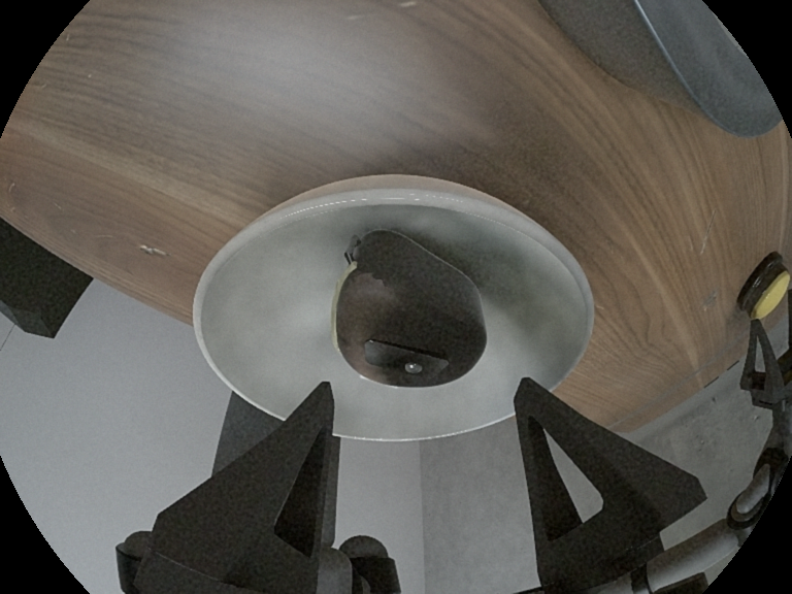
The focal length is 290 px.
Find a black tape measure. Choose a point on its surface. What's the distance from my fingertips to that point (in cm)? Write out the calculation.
Where the fingertips would meet: pixel (427, 393), depth: about 10.6 cm
Black tape measure: pixel (411, 291), depth: about 9.7 cm
Forward = object depth - fingertip depth = 9.7 - 10.6 = -0.9 cm
Right of the fingertips: about -0.7 cm
Down from the fingertips: about -3.8 cm
Total distance = sqrt(forward^2 + right^2 + down^2) = sqrt((-0.9)^2 + (-0.7)^2 + (-3.8)^2) = 4.0 cm
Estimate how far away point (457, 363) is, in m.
0.118
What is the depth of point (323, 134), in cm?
9.7
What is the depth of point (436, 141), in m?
0.100
